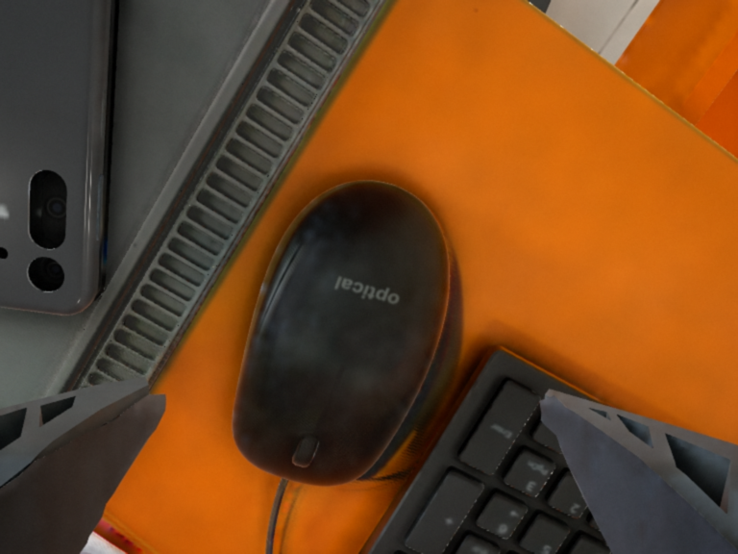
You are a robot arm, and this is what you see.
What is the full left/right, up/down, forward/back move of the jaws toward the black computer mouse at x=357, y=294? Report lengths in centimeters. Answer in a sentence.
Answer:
You'd move 0.1 cm to the right, 0.5 cm up and 6.0 cm forward.
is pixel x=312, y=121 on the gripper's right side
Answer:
No
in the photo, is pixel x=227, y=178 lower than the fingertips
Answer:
No.
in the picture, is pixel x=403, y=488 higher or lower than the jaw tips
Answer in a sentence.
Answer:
Pixel x=403, y=488 is lower in the picture.
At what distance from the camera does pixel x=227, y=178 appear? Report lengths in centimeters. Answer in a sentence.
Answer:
It's 20.1 cm away.
